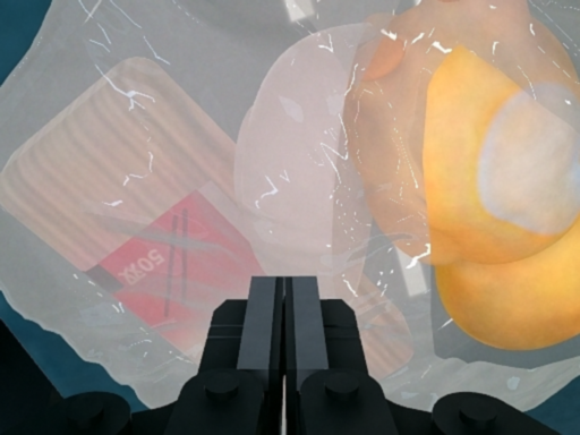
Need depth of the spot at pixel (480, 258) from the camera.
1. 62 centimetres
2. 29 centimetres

2.

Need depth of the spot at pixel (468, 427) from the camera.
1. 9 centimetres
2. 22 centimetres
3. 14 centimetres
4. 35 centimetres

1.

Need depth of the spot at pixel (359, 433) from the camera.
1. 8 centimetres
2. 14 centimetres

1.

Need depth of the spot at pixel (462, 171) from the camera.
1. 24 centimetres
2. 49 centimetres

1.

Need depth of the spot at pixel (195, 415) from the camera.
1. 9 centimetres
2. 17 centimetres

1.

